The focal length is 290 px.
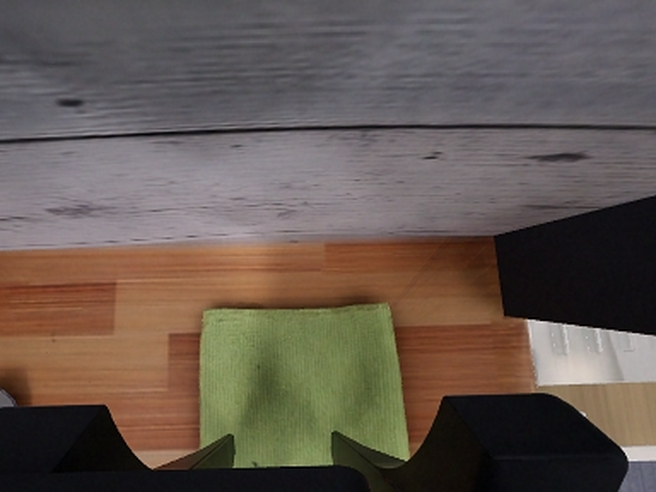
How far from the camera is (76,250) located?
151 mm

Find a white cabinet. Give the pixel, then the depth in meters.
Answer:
(636, 451), 0.311 meters

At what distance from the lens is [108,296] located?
150 mm

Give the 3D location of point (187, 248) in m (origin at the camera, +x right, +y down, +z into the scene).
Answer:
(-0.083, 0.003, 0.161)

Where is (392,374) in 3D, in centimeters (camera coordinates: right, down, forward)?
(3.1, 6.7, 15.7)

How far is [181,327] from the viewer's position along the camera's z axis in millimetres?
155

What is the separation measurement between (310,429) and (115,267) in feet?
0.459

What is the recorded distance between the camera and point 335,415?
0.153 m

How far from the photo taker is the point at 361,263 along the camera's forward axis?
0.578ft

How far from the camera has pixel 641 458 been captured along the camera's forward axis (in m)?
0.311

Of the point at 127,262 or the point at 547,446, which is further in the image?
the point at 127,262

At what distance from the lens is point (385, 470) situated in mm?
77

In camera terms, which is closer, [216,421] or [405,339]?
[216,421]

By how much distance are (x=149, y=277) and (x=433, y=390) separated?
0.563ft

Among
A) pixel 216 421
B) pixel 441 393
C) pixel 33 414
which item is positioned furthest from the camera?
pixel 441 393

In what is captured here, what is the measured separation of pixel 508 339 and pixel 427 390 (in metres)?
0.055

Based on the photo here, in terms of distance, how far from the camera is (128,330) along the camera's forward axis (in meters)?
0.150

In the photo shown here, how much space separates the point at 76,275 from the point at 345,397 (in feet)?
0.542
